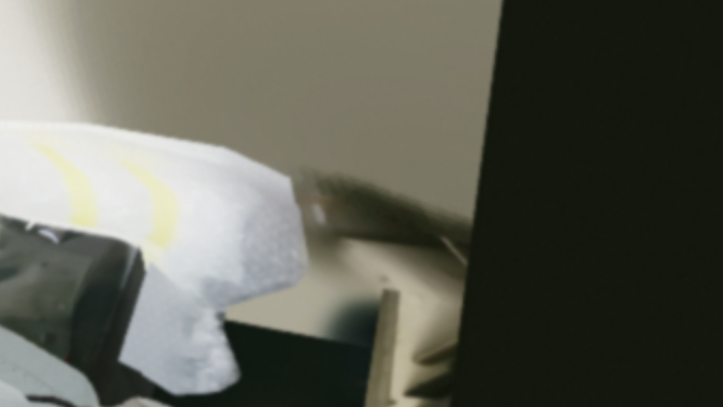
From this vantage point, how far off is the white crumpled packaging at <194, 199>? I need it in cm. Just the number. Answer: 436
The white crumpled packaging at <194, 199> to point <205, 244>, how far? I need it in cm. Just the number. Answer: 4
From this vantage point, how far off is point <205, 244>? I need it in cm. Just the number. Answer: 437
Compute the depth of point <50, 207> in camera coordinates. I need it in cm. Just the number. Answer: 438
Quick one: depth of point <205, 354>? I need it in cm. Just the number. Answer: 436
Tell me the distance from the viewpoint to point <61, 132>. I need it in cm. Just the number. Answer: 432
Looking at this photo, what's the depth of point <216, 317>? I need it in cm. Just the number. Answer: 438
How far from the camera would you say point <186, 384> is? I need it in cm. Just the number. Answer: 434
